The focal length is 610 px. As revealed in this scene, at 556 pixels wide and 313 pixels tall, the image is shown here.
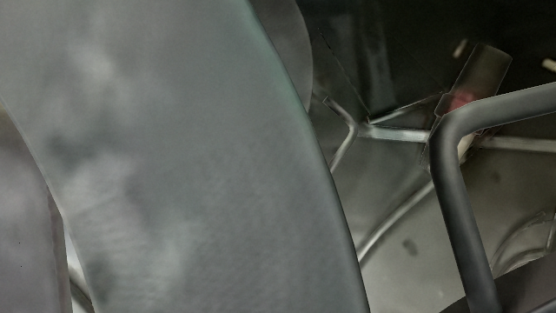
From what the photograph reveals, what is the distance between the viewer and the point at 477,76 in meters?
0.888

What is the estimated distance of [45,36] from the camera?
0.099m

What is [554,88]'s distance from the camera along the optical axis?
0.518 feet

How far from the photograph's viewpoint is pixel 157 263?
98mm

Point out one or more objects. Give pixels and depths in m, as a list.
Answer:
- grey cable (407, 204): 0.930 m

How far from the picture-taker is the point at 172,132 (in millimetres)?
99

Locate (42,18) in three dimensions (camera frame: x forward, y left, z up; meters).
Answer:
(0.099, 0.039, 0.023)

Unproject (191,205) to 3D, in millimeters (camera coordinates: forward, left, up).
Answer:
(99, 14, -8)

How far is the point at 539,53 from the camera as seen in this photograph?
3.079 ft

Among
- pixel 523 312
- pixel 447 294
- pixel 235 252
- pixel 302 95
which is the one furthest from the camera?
pixel 447 294

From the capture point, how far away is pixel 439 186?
0.156 m

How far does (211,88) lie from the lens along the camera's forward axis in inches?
3.91

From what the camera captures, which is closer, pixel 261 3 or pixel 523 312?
pixel 523 312

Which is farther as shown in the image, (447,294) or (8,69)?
(447,294)

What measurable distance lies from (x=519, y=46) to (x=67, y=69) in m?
0.947

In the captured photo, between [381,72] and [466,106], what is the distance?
797 millimetres

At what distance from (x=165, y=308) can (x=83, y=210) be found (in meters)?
0.021
